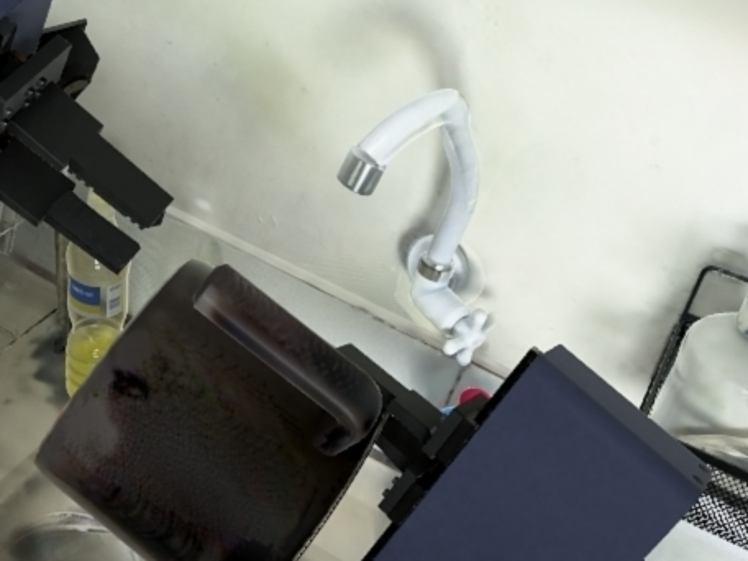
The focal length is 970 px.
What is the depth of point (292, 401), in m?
0.434
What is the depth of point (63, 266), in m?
0.977
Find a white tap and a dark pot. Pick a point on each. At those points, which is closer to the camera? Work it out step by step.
White tap: pixel (448, 299), depth ≈ 75.6 cm
Dark pot: pixel (146, 440), depth ≈ 42.1 cm
Compare the depths: 42.1 < 75.6
Closer: dark pot
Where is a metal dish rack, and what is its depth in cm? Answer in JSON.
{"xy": [61, 310], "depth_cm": 101.1}
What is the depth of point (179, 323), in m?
0.435
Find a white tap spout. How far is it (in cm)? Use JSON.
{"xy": [387, 132], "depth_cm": 56.0}
